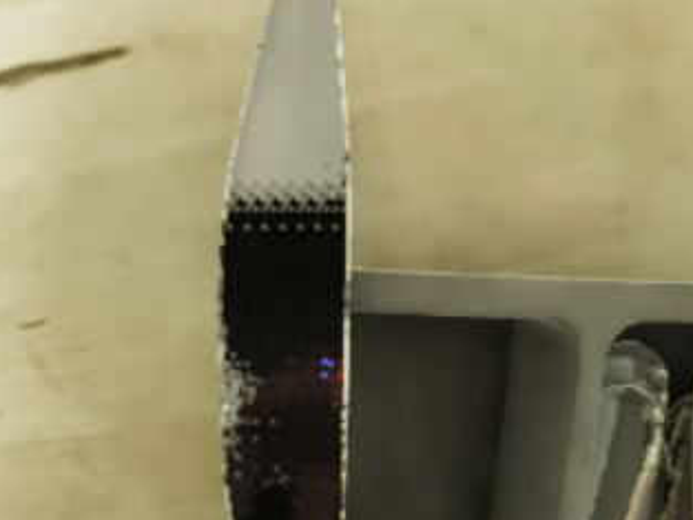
Find the real distance, not the image one, between the spot at pixel (361,297) and the spot at pixel (499,476). (in centimeters) Answer in JSON.
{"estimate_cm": 7.9}
Find the real distance, not the image one, between the spot at pixel (339,211) and the spot at pixel (497,472). (in centimeters) Answer in JSON.
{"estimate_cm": 10.8}
Find the real distance, not the image one, between the spot at pixel (671,364) and the spot at pixel (687,434). (in centimeters) Answer in JSON.
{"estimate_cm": 2.2}
Find out if the spot at pixel (297,344) is farther than 32 centimetres from the camera
Answer in JSON.
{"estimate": false}
